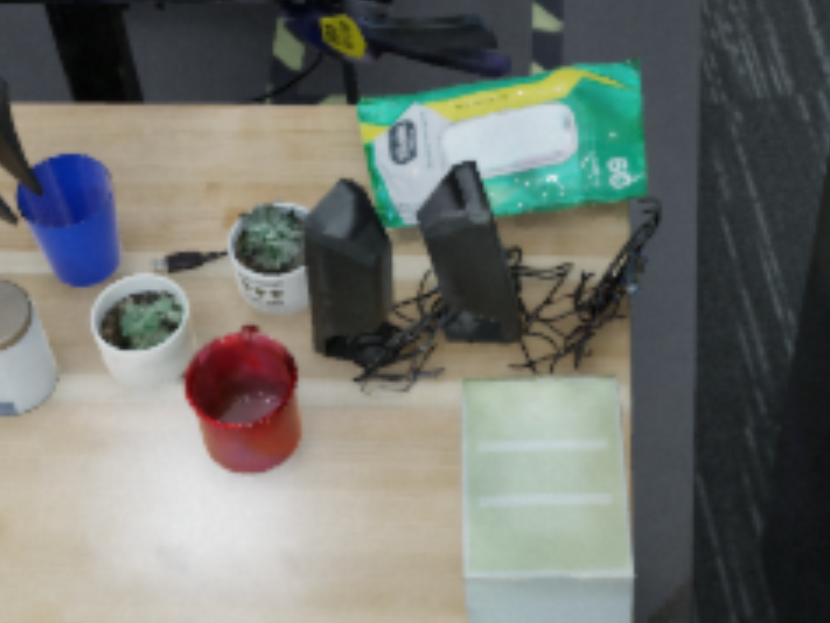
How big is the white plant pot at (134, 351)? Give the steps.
Real size ≈ 9.7 cm
Edges: (123, 276), (167, 384)
Size in the image = sqrt((167 - 123)^2 + (384 - 276)^2) = 117 px
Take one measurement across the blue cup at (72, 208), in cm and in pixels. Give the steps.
Real size ≈ 11.7 cm
Edges: (47, 158), (108, 279)
Size in the image = sqrt((108 - 47)^2 + (279 - 158)^2) = 136 px
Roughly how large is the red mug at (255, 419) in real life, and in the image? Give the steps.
Real size ≈ 11.2 cm
Edges: (223, 336), (274, 468)
Size in the image = sqrt((274 - 223)^2 + (468 - 336)^2) = 142 px
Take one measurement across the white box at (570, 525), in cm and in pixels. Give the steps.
Real size ≈ 11.3 cm
Edges: (463, 528), (630, 524)
Size in the image = sqrt((630 - 463)^2 + (528 - 524)^2) = 167 px
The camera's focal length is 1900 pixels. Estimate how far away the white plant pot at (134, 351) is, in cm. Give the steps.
Distance from the camera = focal length * real size / size in the image = 1900 * 9.7 / 117 = 157.5 cm
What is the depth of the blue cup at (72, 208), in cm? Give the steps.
Distance from the camera = focal length * real size / size in the image = 1900 * 11.7 / 136 = 163.5 cm
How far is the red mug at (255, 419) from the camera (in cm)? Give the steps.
Distance from the camera = focal length * real size / size in the image = 1900 * 11.2 / 142 = 149.9 cm
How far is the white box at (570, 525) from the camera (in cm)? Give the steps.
Distance from the camera = focal length * real size / size in the image = 1900 * 11.3 / 167 = 128.6 cm
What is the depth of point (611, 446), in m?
1.320
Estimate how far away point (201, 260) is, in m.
1.637
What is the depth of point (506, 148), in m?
1.657
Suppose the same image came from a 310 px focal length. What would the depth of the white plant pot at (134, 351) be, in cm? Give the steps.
Distance from the camera = focal length * real size / size in the image = 310 * 9.7 / 117 = 25.7 cm
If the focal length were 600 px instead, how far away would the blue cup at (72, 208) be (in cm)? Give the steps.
Distance from the camera = focal length * real size / size in the image = 600 * 11.7 / 136 = 51.6 cm
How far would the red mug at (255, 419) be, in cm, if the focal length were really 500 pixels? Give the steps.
Distance from the camera = focal length * real size / size in the image = 500 * 11.2 / 142 = 39.4 cm
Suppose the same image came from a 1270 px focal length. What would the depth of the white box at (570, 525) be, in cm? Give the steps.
Distance from the camera = focal length * real size / size in the image = 1270 * 11.3 / 167 = 85.9 cm
